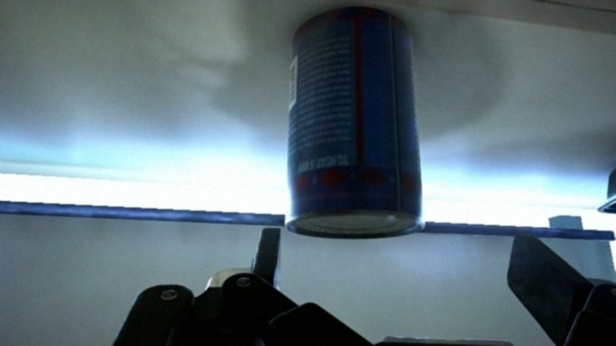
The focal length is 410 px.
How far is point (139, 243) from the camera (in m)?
0.518
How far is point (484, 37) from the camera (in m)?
0.246
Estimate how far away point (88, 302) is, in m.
0.489
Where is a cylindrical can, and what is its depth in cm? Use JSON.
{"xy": [338, 52], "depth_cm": 21.3}
